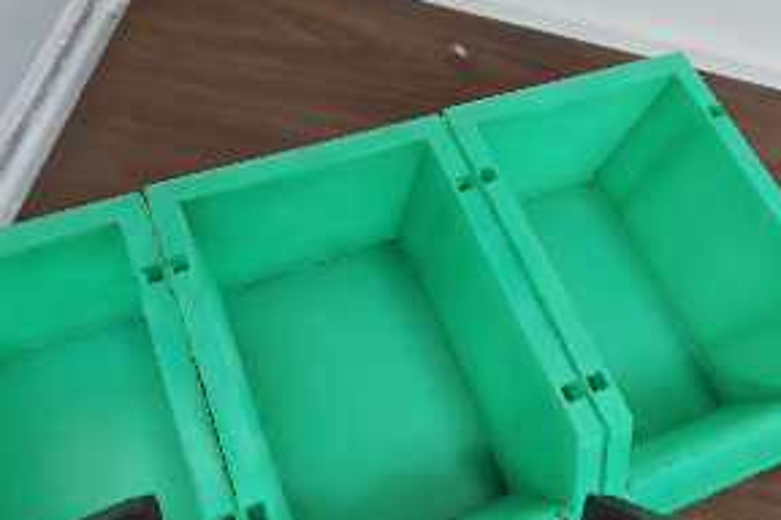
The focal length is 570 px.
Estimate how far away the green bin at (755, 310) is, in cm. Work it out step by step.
Physical size ≈ 18.4 cm
Edges: (596, 73), (763, 470)
Size in the image = √((763 - 596)² + (470 - 73)²) = 431 px
Distance from the camera = focal length · physical size / size in the image = 570 · 18.4 / 431 = 24.3 cm
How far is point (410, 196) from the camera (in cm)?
26.3
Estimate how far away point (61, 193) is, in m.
0.293
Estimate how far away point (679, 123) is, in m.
0.258
